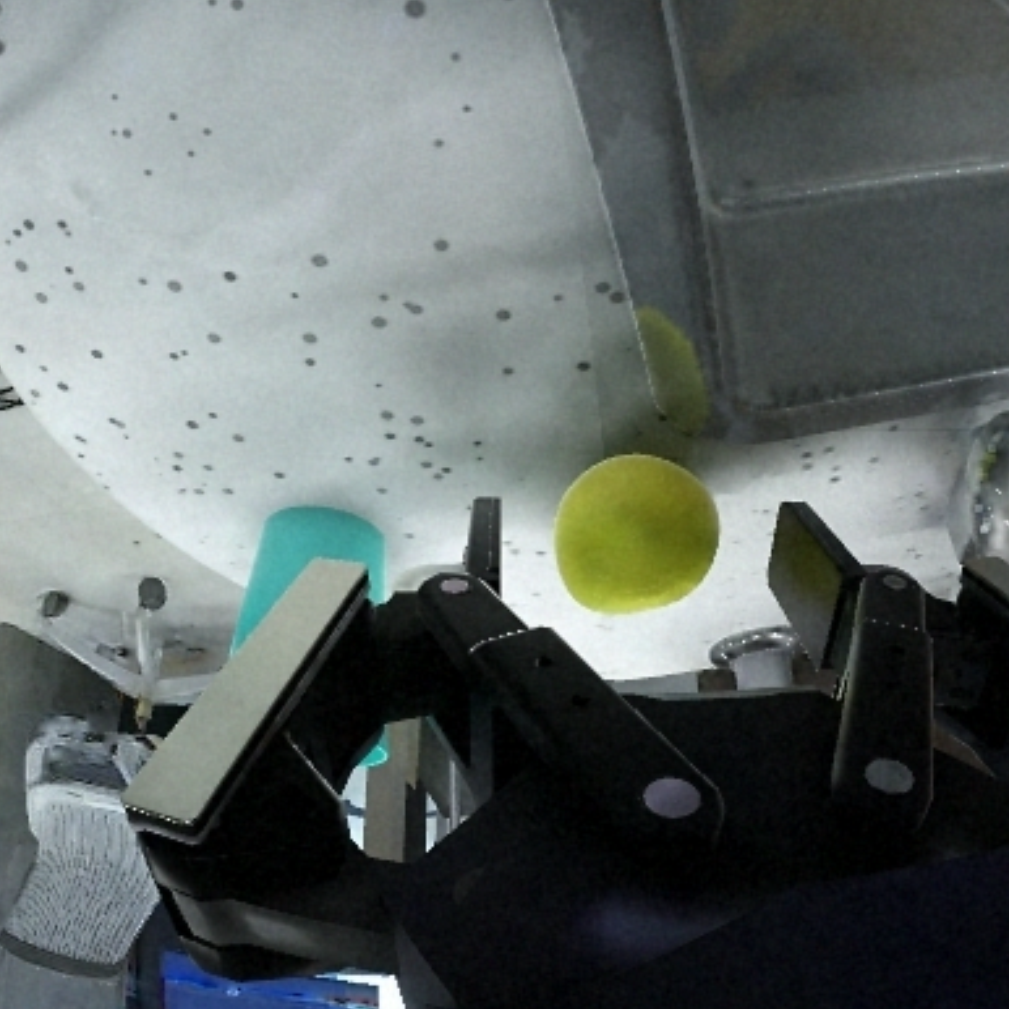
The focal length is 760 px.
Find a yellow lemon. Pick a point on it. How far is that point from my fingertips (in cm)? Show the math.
Where the fingertips would meet: at (637, 527), depth ≈ 17.2 cm
Yellow lemon: at (628, 550), depth ≈ 15.7 cm
Ahead = object depth - fingertip depth = 15.7 - 17.2 = -1.5 cm
Right of the fingertips ≈ -0.4 cm
Down from the fingertips ≈ 0.3 cm
Total distance = √(ahead² + right² + down²) = √((-1.5)² + (-0.4)² + 0.3²) = 1.6 cm
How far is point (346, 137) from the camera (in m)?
0.116
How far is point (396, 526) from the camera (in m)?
0.219
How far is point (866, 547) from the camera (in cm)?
23.5
